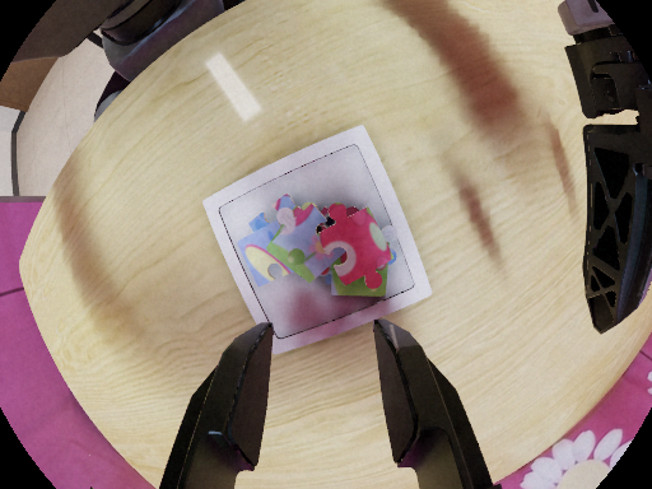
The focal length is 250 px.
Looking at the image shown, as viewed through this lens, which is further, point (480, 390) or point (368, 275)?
point (480, 390)

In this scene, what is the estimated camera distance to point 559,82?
0.120m

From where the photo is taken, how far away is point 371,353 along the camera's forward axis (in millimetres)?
153

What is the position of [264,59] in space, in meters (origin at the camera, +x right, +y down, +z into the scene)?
(-0.042, -0.127, 0.136)

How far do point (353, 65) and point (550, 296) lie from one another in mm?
227

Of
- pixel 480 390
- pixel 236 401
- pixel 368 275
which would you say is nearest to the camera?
pixel 236 401

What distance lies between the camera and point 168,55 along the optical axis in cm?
13.7

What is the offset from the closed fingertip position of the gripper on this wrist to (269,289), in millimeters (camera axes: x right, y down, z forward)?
(-34, -5, 55)

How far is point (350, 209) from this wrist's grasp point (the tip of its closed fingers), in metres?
0.067

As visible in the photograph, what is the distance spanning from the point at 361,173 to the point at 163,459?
39.4 centimetres

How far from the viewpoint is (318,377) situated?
157mm

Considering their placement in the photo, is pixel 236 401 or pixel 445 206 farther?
pixel 445 206

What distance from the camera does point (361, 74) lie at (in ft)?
0.440

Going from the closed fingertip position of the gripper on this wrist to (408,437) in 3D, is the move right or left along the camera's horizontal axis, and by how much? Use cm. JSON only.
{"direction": "right", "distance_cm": 1.9}

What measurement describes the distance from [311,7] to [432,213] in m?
0.177

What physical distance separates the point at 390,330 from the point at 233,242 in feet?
0.357

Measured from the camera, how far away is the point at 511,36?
119 mm

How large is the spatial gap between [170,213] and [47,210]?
22.0 cm

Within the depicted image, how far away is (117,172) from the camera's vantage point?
150 mm

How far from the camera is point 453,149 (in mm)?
136

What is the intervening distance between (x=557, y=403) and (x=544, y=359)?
3.74 inches

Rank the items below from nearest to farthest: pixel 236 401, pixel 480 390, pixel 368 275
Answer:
pixel 236 401 < pixel 368 275 < pixel 480 390

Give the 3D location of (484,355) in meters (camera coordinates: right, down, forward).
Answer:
(0.119, 0.084, 0.149)

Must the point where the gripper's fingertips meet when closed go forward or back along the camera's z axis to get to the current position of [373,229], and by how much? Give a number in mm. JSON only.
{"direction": "forward", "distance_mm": 32}

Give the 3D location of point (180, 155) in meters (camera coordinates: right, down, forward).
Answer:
(-0.101, -0.061, 0.146)

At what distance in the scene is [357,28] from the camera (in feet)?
0.425

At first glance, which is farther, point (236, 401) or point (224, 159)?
point (224, 159)
